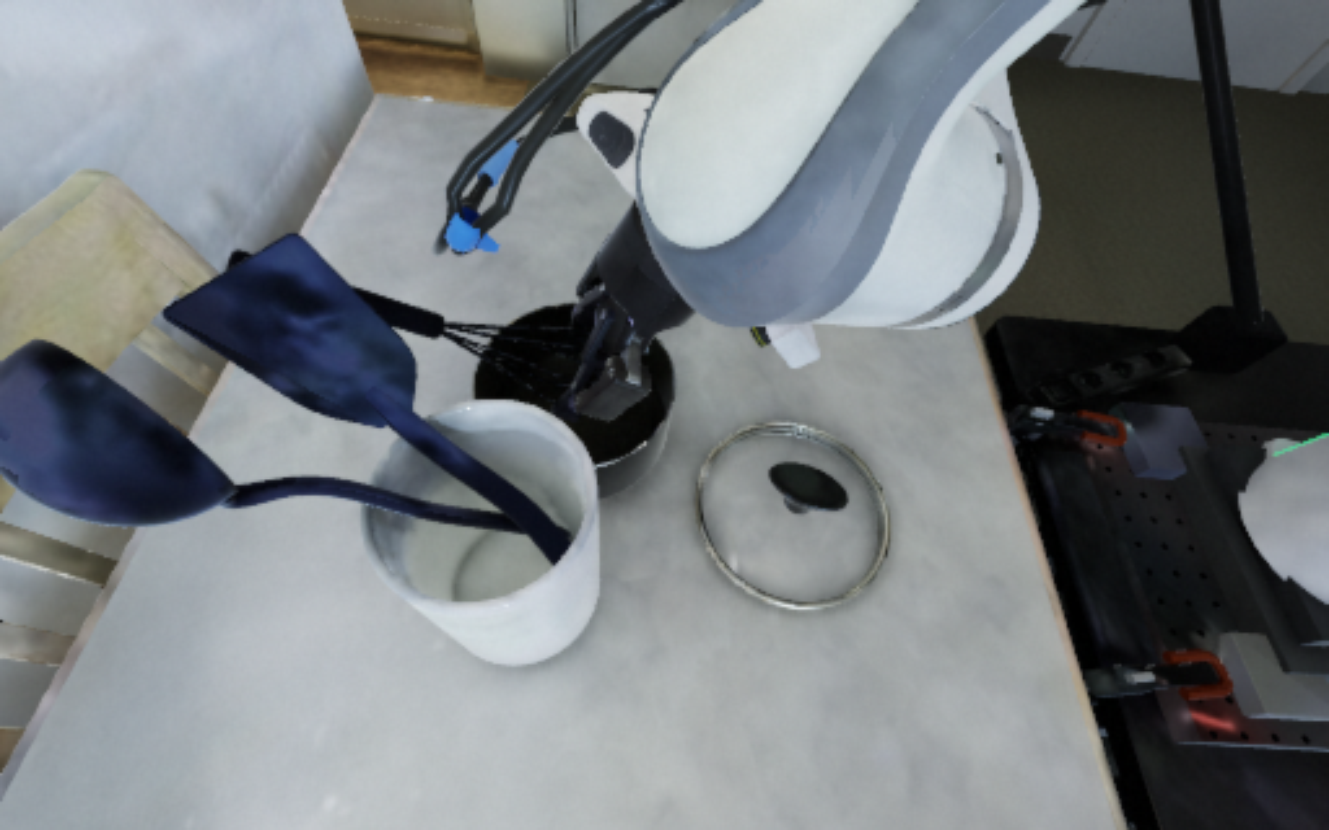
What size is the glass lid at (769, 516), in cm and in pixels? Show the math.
Real span: about 17.0 cm
Edge pixels: (695, 516), (890, 516)
Span in the image = 890 - 695 = 195 px
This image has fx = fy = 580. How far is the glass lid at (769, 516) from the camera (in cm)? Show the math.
Distance = focal length * real span / span in the image = 580 * 17.0 / 195 = 50.6 cm
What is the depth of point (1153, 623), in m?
0.486
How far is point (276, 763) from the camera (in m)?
0.385
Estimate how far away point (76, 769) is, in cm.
37.5
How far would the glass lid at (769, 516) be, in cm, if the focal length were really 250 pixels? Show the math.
Distance = focal length * real span / span in the image = 250 * 17.0 / 195 = 21.8 cm
